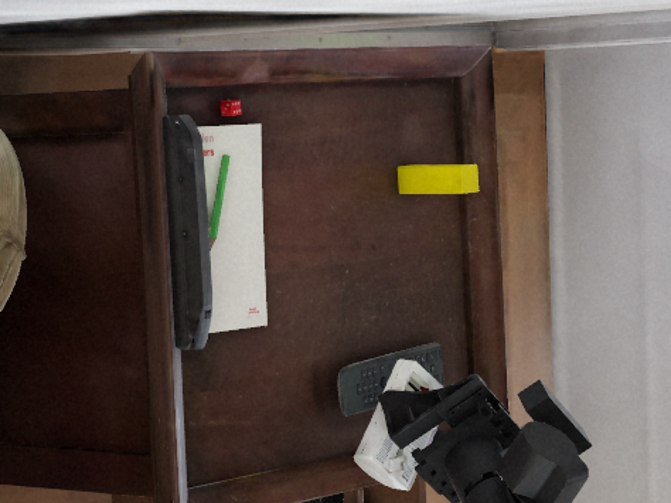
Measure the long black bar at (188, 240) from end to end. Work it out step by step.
Real size ≈ 20.9 cm
Edges: (182, 114), (195, 349)
Apparent size = √((195 − 182)² + (349 − 114)²) = 235 px
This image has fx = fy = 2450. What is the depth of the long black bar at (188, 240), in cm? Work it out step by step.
Distance = focal length × real size / apparent size = 2450 × 20.9 / 235 = 217.9 cm
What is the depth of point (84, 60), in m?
3.030
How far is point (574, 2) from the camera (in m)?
2.355
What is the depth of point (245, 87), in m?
2.284
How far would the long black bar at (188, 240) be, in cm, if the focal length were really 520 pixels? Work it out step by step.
Distance = focal length × real size / apparent size = 520 × 20.9 / 235 = 46.2 cm
